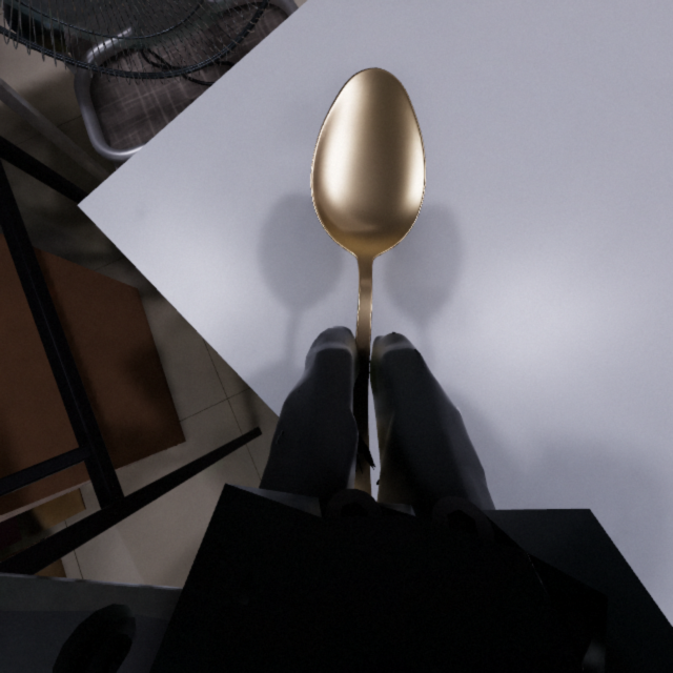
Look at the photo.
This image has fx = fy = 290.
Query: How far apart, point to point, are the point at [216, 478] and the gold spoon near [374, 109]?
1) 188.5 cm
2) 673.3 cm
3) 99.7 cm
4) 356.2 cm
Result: 3)
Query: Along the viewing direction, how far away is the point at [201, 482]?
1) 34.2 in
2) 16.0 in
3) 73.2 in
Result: 1)
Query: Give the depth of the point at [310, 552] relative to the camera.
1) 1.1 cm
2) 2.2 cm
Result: 2)
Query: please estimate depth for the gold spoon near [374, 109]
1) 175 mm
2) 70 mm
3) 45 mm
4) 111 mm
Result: 4)
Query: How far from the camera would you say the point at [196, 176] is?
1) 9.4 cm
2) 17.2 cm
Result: 2)
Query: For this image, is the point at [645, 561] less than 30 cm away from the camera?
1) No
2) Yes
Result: 2)
